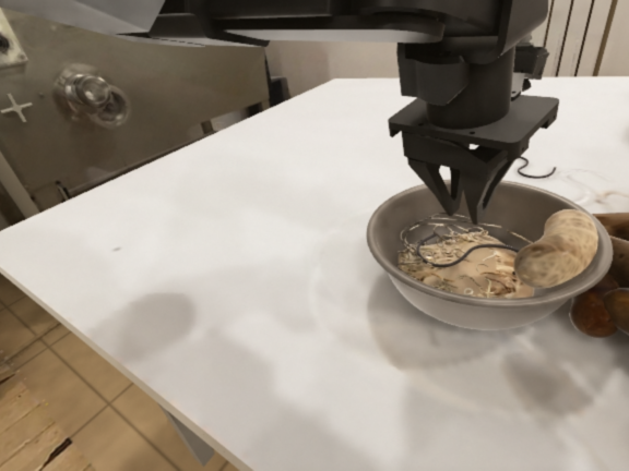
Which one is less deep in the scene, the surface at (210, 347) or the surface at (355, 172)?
the surface at (210, 347)

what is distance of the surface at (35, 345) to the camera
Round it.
146 centimetres

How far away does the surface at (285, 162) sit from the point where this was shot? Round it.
69 centimetres

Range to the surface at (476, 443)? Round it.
24 centimetres

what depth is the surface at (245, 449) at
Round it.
26 centimetres

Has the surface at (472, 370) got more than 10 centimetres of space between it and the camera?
yes

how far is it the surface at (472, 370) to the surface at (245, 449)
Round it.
18 centimetres

